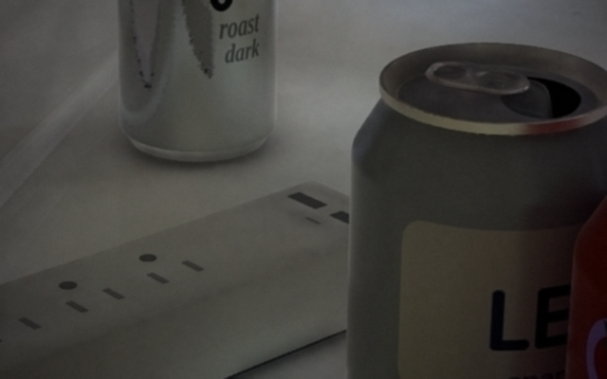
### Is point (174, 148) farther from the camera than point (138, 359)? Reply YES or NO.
YES

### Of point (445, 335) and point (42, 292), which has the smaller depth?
Point (445, 335)

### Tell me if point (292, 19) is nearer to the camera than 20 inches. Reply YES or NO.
NO

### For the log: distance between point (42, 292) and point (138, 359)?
Approximately 1.4 inches

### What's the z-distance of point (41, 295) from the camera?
Approximately 23.4 inches

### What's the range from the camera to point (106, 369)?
Approximately 22.8 inches

